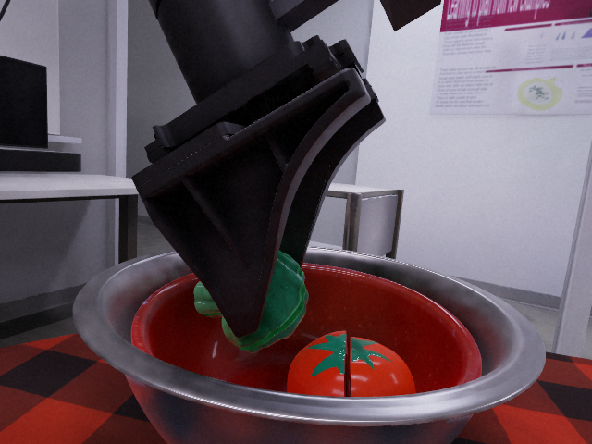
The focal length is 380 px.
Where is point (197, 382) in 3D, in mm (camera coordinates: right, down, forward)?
(-26, 43, 101)

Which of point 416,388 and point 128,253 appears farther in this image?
point 128,253

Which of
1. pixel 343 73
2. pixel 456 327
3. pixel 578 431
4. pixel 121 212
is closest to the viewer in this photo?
pixel 343 73

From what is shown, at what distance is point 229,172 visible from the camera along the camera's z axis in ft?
0.53

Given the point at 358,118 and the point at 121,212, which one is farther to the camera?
the point at 121,212

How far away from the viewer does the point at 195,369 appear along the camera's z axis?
0.21m

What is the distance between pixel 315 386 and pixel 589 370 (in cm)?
24.7

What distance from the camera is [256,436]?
110 mm

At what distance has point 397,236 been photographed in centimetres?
141.2

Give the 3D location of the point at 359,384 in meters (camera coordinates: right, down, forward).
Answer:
(0.026, 0.067, 0.160)

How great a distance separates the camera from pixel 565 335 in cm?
126.1

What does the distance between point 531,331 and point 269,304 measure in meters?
0.11

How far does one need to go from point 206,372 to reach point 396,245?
126.9 cm

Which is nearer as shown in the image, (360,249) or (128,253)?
(360,249)

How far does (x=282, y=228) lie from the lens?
0.16 meters

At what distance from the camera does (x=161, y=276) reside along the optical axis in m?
0.22

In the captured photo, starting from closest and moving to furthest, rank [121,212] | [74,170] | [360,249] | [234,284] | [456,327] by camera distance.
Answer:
[234,284] < [456,327] < [74,170] < [360,249] < [121,212]

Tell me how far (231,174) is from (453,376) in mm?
134

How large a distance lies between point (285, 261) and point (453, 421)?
0.11 m

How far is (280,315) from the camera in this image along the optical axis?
187 mm

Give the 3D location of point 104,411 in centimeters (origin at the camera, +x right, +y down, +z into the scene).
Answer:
(-10.0, 9.9, 19.7)

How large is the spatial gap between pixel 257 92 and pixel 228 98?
0.01 m

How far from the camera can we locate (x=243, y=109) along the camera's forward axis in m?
0.17
